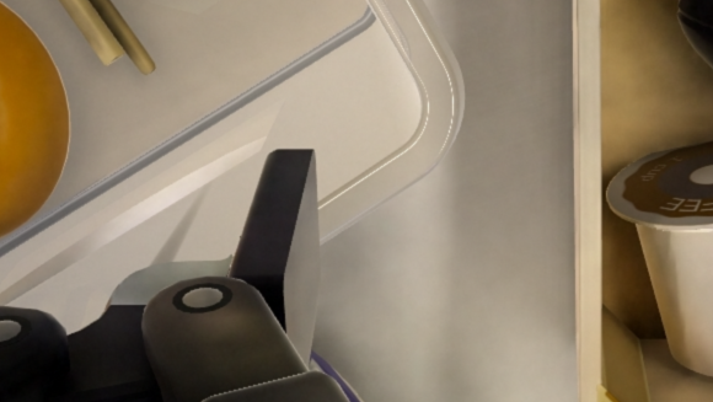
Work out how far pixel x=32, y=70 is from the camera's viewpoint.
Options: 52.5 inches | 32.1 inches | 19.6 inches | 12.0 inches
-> 12.0 inches
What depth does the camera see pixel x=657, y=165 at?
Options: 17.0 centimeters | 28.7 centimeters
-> 28.7 centimeters
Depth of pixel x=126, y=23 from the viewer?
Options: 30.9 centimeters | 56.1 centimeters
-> 30.9 centimeters
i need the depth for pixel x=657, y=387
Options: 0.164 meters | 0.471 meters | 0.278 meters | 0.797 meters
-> 0.278 meters
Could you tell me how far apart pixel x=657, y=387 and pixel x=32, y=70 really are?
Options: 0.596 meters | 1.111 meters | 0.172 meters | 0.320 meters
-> 0.172 meters
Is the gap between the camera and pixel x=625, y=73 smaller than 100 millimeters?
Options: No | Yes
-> No
